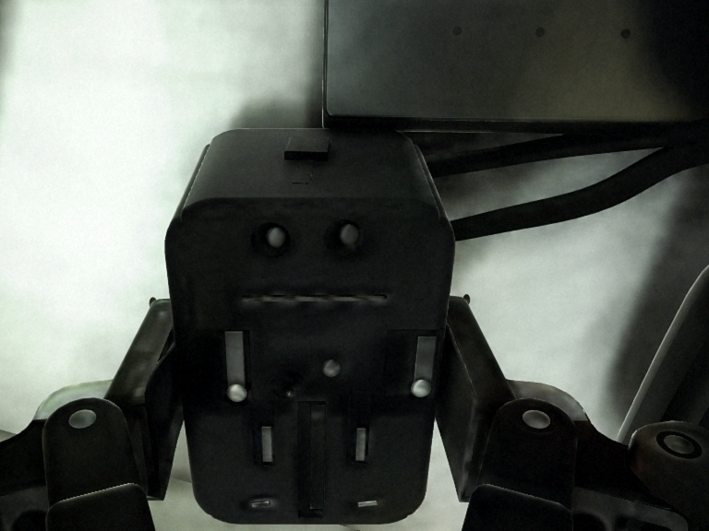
Input: What's the z-distance of the surface at column 34, row 344 from the camera?
Output: 180mm.
Input: Find the real distance, not the image one, between the surface at column 66, row 335 and the black travel adapter located at column 322, row 366.
Output: 94mm.
Input: Pick the nearer of the surface at column 66, row 335 and the black travel adapter located at column 322, row 366.
Output: The black travel adapter located at column 322, row 366.
Input: How far does the camera sit from the surface at column 279, row 176?
Output: 115mm.
Input: Along the viewing direction, how far away is the surface at column 460, row 359?
Output: 120mm.
